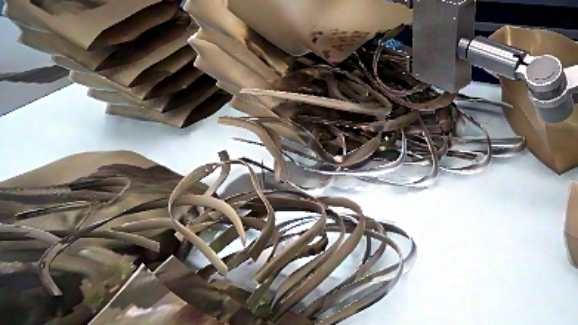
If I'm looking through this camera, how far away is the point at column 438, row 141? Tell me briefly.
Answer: About 1288 millimeters from the camera.
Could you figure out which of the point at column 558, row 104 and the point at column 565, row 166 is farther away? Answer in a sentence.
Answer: That's the point at column 565, row 166.
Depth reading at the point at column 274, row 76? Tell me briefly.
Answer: Close to 1224 millimeters.
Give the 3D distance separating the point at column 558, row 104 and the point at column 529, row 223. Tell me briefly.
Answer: Approximately 181 millimeters.
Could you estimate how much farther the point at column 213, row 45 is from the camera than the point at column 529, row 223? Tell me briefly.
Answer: Close to 303 millimeters.
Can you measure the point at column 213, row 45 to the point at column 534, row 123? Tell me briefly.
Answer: Best guess: 586 millimeters.
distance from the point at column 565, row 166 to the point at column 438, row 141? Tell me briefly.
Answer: 250 millimeters or so.
